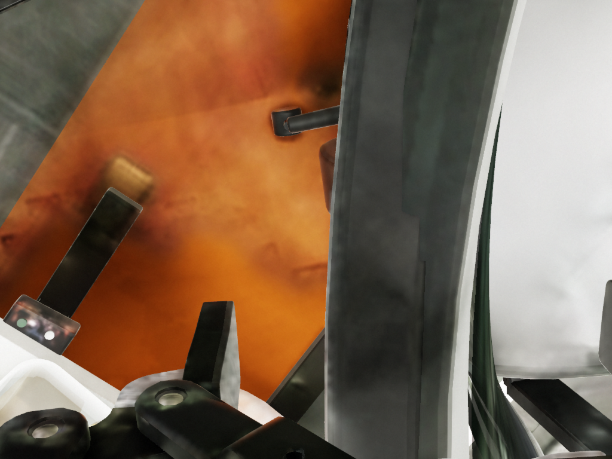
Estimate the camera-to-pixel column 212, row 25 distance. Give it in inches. 45 inches.
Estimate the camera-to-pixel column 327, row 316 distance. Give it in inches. 5 inches.
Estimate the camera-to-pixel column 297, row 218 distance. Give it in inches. 50 inches.
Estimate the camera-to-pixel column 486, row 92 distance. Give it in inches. 5 inches.
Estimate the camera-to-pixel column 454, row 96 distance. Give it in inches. 5 inches.
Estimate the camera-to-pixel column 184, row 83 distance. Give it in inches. 46 inches.
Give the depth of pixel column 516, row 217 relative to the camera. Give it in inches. 27 inches.
